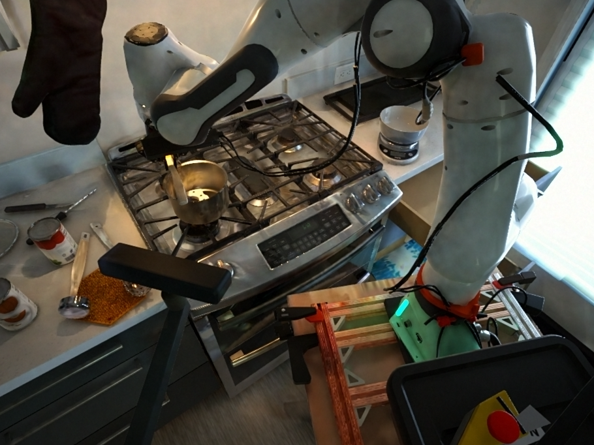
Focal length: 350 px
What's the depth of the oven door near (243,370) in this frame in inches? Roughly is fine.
Approx. 55 inches
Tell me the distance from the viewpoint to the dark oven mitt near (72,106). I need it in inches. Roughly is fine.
Approx. 30 inches
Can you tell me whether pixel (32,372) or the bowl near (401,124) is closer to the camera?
Pixel (32,372)
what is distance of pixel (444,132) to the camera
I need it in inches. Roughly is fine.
Approx. 19 inches
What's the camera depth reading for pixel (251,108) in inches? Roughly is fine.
Approx. 55 inches
